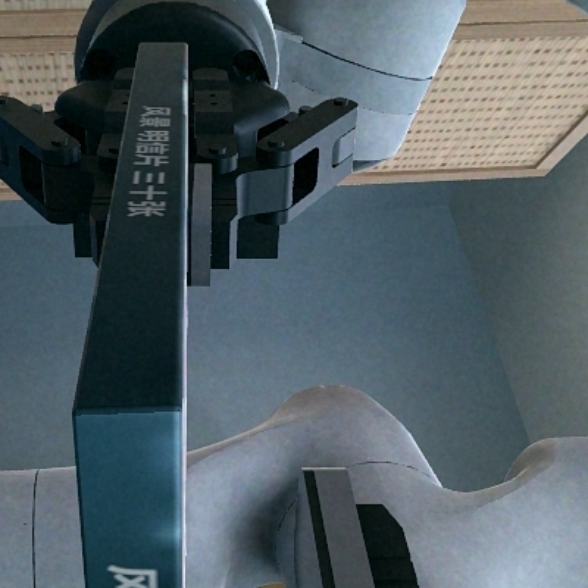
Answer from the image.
Q1. how far to strafe and how far to raise or lower to aim at the surface at (200,172)
(Unit: centimetres) A rough figure will do. Format: JSON Use signs: + is right and down.
A1. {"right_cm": 1, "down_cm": 0}

Q2. Estimate how far from the lens the surface at (413,521) is. (Unit: centimetres) A rough figure will do. Format: JSON
A2. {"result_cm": 48}

Q3. Tell me the sideways offset of the surface at (413,521) relative to the end effector. (Unit: centimetres) A rough figure will do. Format: JSON Positive means right.
A3. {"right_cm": 12}

